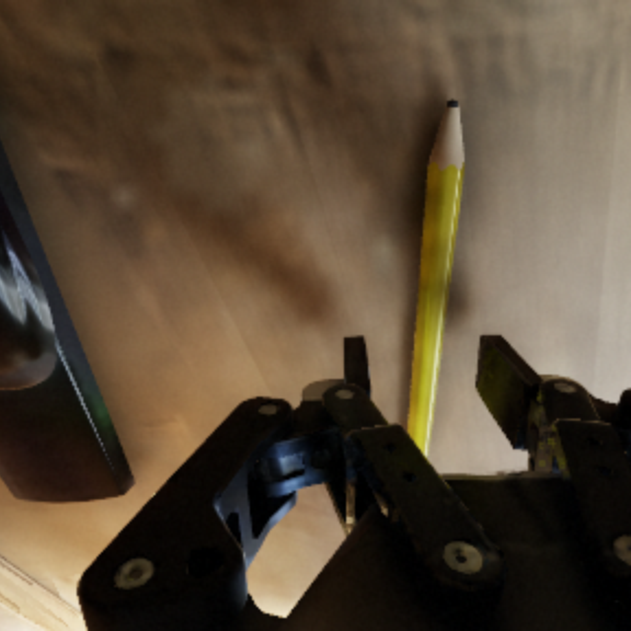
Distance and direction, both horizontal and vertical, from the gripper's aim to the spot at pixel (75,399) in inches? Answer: 4.8 inches left / 0.6 inches down
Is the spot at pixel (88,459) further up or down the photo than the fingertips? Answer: Down
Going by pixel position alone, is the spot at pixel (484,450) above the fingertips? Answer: No
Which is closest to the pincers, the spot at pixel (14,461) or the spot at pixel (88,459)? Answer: The spot at pixel (88,459)
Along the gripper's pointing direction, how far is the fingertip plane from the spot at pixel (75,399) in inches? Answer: 0.2 inches
